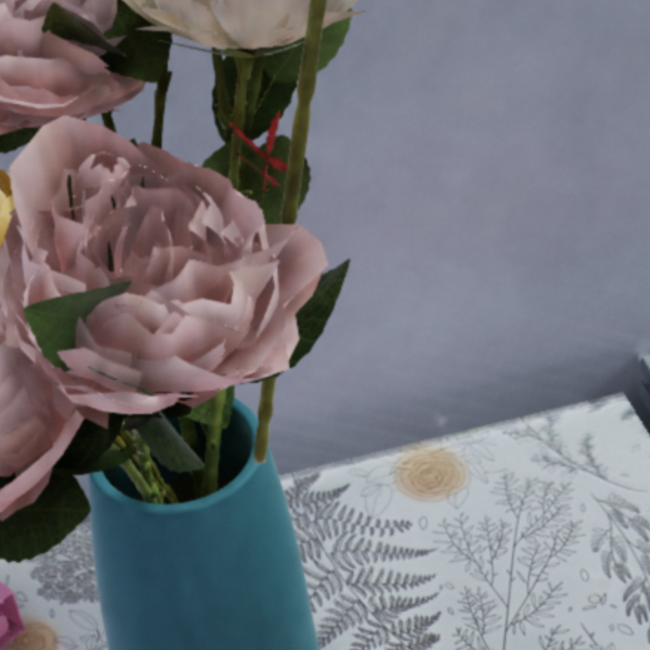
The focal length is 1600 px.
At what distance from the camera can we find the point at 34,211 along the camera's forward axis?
1.380ft

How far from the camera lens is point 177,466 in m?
0.426

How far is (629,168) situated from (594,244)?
1.89 inches

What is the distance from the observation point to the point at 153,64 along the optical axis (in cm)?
56.4

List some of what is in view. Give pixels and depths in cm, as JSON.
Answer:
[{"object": "pink flowers", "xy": [88, 327], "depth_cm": 40.1}]

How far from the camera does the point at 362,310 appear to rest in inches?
34.68

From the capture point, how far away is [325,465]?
2.966ft

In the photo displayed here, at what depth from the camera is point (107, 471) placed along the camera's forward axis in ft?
2.086

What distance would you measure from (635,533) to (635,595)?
4.3 cm

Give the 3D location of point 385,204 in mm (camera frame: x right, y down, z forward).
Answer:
(30, -62, 840)

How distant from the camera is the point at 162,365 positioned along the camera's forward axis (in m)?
0.405

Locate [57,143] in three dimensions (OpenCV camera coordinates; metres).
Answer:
(-0.070, -0.048, 0.423)

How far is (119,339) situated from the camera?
0.404 metres
